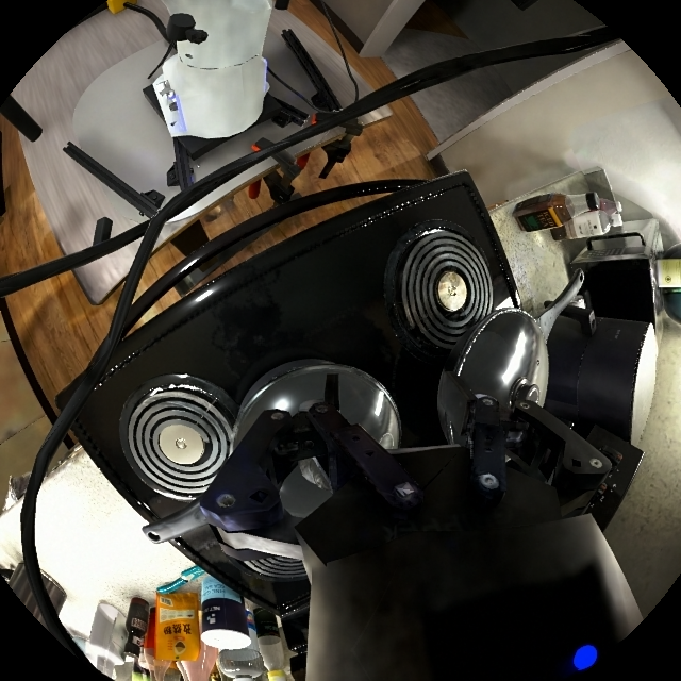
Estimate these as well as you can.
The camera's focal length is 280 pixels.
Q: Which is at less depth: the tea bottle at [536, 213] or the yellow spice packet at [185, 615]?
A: the yellow spice packet
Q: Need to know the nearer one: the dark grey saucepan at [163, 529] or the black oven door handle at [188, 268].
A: the dark grey saucepan
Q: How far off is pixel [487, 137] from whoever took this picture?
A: 1010 millimeters
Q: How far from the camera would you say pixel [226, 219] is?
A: 1116 millimeters
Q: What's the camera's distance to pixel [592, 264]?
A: 545 millimeters
